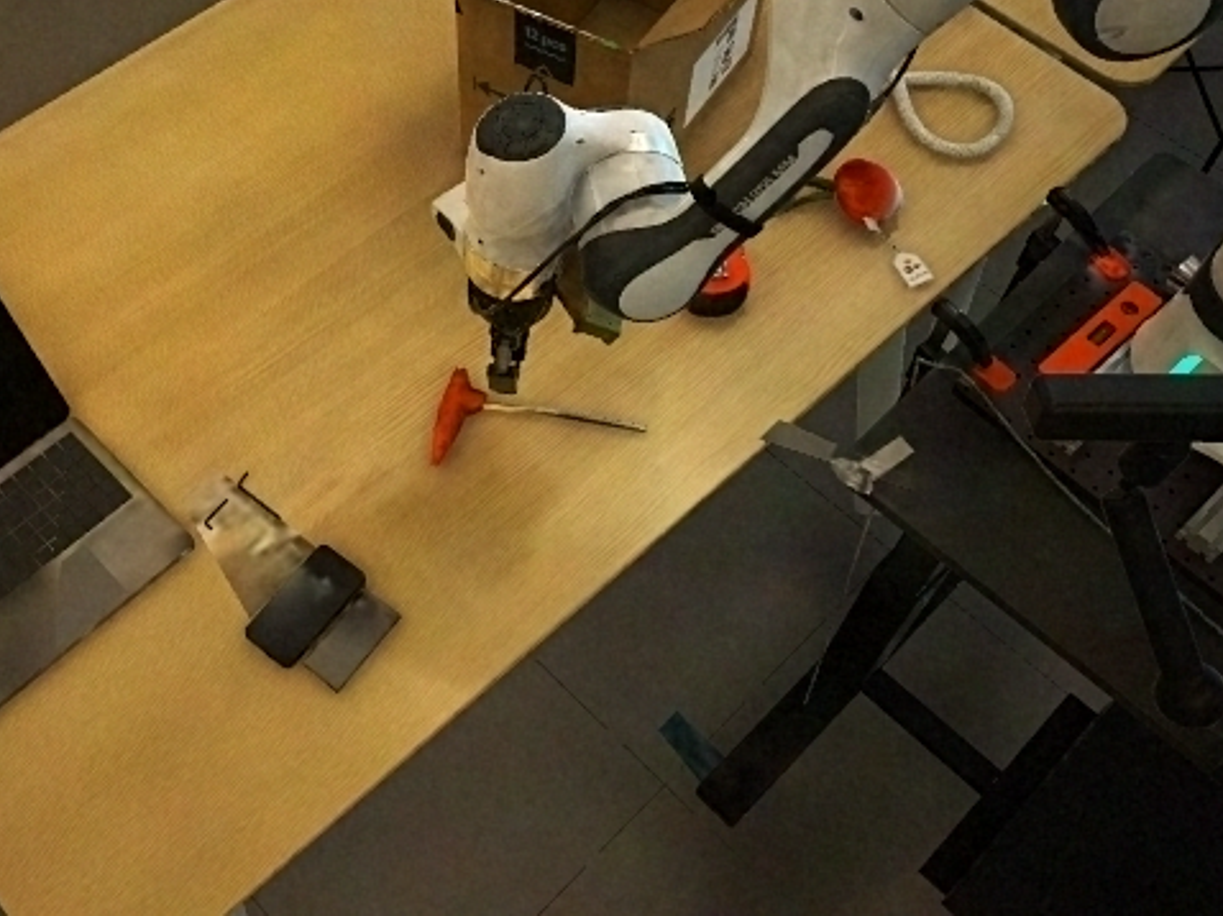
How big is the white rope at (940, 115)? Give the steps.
True span: about 13.0 cm
Edge pixels: (900, 115), (1012, 115)
Apparent span = 1012 - 900 = 112 px
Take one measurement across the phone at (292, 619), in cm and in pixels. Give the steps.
True span: about 11.7 cm
Edge pixels: (264, 652), (346, 560)
Apparent span = sqrt((346 - 264)^2 + (652 - 560)^2) = 123 px
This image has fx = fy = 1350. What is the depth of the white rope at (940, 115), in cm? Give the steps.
Depth = focal length * true span / apparent span = 1350 * 13.0 / 112 = 156.7 cm
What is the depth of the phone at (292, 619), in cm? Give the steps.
Depth = focal length * true span / apparent span = 1350 * 11.7 / 123 = 128.4 cm
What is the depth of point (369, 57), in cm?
167.2
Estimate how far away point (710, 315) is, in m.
1.45
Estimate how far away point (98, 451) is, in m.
1.38
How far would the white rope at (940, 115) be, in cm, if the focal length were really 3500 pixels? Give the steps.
Depth = focal length * true span / apparent span = 3500 * 13.0 / 112 = 406.2 cm
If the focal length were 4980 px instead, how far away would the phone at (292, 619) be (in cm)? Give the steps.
Depth = focal length * true span / apparent span = 4980 * 11.7 / 123 = 473.7 cm
